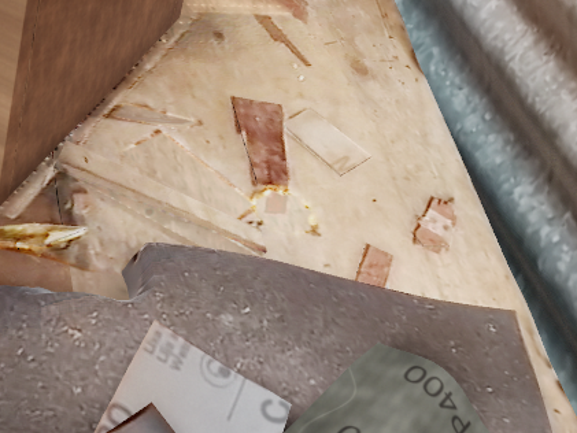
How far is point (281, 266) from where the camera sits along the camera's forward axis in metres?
0.592

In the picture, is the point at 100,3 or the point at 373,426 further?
the point at 100,3

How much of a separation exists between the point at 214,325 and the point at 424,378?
0.095m

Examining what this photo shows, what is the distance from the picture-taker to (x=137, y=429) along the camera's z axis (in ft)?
1.675

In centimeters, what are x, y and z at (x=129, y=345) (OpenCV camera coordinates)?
(-6.7, 5.4, 53.7)

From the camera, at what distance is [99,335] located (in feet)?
1.759

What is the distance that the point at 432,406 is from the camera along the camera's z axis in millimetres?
555

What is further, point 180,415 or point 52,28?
point 52,28

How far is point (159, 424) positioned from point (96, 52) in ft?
0.659

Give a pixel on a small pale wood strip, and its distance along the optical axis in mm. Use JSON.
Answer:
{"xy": [340, 150], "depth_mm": 687}

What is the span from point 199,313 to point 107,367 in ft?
0.164

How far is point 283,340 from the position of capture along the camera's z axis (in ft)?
1.851

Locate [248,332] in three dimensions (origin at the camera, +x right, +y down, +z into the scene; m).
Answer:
(-0.017, 0.051, 0.560)

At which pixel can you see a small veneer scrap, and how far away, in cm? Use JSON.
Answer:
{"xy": [440, 228], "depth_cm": 66.5}

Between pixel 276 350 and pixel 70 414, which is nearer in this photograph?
pixel 70 414

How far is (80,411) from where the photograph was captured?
51.4 cm

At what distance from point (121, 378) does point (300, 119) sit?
0.720 ft

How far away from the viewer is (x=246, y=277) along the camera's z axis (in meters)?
0.579

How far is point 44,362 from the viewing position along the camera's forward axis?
1.717 ft
